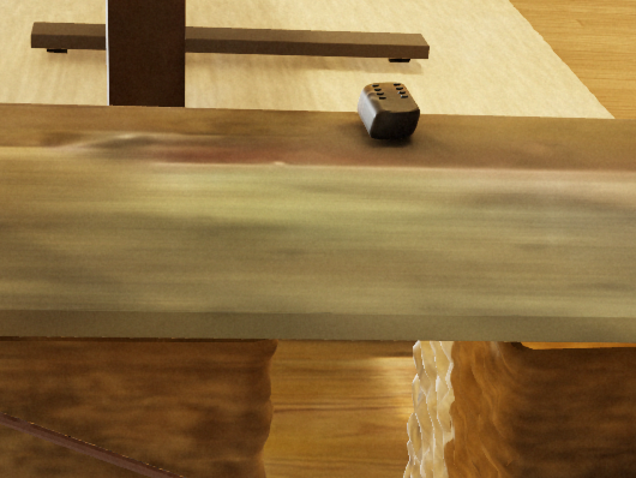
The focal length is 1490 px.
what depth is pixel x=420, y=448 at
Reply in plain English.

The distance between the lens and pixel x=420, y=448 is 106.3 centimeters.

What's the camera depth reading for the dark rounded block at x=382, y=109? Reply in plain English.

The camera sees the dark rounded block at x=382, y=109 at a depth of 96.3 centimeters.

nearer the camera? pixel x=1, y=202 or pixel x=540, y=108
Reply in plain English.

Depth-wise, of pixel x=1, y=202 and pixel x=540, y=108, the nearer is pixel x=1, y=202.

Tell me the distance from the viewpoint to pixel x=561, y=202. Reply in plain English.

The depth of pixel x=561, y=202 is 88.0 centimeters.

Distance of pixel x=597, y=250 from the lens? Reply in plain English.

The distance between the lens and pixel x=597, y=250 is 81.2 centimeters.

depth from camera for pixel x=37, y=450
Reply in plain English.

In camera coordinates, pixel x=37, y=450 has a depth of 78.1 centimeters.

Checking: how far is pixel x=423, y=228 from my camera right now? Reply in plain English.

The picture puts pixel x=423, y=228 at a depth of 82.8 centimeters.

